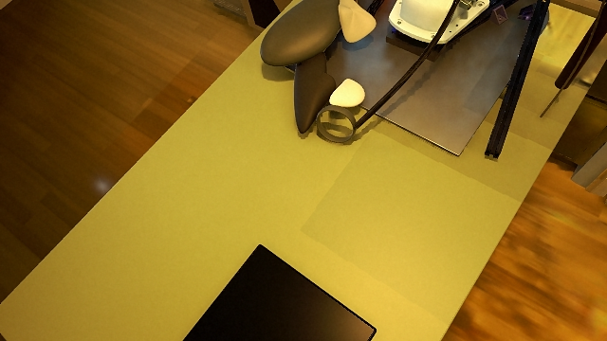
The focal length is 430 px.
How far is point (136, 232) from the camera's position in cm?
83.8

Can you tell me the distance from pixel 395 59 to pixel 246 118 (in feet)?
1.148

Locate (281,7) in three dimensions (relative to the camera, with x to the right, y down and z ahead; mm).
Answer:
(-91, -669, 1757)

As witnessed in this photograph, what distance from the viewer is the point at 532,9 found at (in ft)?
2.994

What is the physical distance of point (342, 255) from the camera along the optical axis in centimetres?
76.3

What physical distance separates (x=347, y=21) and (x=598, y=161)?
1150 mm

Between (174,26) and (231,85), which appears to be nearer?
(231,85)

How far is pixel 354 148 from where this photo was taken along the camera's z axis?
2.817 ft

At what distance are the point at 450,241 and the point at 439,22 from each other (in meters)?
0.435

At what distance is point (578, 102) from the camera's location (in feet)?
2.750

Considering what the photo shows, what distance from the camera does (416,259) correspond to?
0.743 meters

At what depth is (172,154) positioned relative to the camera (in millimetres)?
910

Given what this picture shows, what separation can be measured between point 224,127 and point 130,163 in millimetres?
1216

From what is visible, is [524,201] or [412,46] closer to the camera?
[412,46]

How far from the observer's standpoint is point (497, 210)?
0.763 meters

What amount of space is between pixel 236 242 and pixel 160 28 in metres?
1.908

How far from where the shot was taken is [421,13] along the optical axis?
864mm

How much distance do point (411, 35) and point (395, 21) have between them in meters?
0.049

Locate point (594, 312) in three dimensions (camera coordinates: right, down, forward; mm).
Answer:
(984, 480, 1456)

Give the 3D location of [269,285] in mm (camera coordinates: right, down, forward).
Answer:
(-58, 199, 741)

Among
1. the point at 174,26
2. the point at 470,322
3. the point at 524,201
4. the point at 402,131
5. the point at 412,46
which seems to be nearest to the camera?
the point at 402,131

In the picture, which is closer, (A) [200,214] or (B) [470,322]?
(A) [200,214]

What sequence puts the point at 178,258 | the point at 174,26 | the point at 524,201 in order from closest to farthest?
the point at 178,258 < the point at 524,201 < the point at 174,26
